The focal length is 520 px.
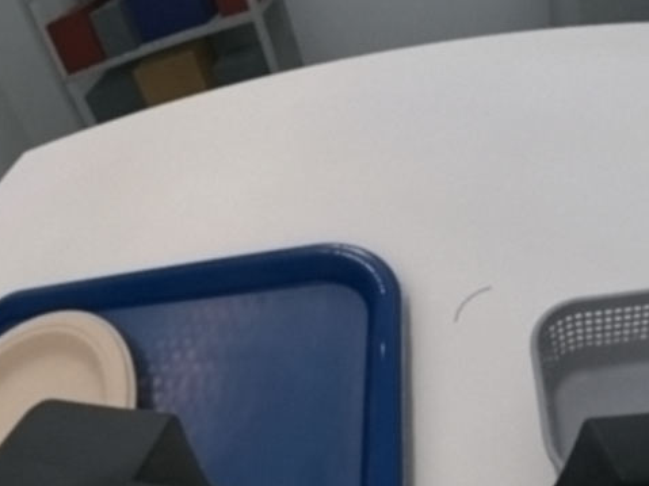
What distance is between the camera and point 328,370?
29.5cm

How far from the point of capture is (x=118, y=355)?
0.321 metres

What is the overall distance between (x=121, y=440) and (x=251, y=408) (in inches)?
10.09

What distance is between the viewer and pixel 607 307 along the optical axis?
214mm

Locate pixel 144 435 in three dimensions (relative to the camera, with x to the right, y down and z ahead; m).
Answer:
(-0.019, 0.019, 0.048)

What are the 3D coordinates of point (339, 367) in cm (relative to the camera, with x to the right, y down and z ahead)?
(0.8, 7.2, 29.5)

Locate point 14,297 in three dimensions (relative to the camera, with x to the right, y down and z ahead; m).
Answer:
(-0.295, 0.048, 0.431)

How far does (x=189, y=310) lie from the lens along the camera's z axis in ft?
1.210

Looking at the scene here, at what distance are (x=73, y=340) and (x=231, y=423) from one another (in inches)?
6.07

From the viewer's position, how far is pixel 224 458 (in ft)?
0.885

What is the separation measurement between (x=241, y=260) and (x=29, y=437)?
32.3 centimetres

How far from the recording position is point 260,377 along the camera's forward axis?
0.306 m

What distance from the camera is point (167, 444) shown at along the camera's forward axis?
0.160 feet

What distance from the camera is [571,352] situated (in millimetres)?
234

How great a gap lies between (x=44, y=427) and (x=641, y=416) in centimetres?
6.4

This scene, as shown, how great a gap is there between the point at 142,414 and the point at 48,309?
17.16 inches

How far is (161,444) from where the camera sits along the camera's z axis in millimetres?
48
